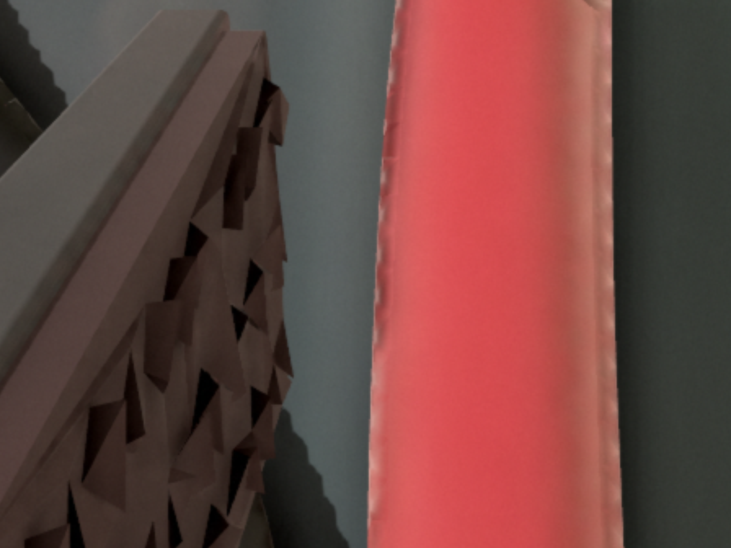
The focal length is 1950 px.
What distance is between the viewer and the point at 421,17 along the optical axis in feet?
0.483

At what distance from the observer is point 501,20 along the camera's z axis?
145mm

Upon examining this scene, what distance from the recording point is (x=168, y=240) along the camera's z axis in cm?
7.1

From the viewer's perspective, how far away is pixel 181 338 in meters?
0.070

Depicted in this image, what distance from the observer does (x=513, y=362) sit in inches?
5.41

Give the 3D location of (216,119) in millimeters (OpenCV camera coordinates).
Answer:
(-6, -6, 81)

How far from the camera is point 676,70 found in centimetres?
16.4

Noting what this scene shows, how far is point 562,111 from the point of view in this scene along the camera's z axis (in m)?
0.143

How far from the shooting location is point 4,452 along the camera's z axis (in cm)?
5.3

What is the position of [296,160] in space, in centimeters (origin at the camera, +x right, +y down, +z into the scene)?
(-0.6, -1.0, 16.5)

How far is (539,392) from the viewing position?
0.137 metres

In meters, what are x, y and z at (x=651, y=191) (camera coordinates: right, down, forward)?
(0.024, -0.007, 0.161)
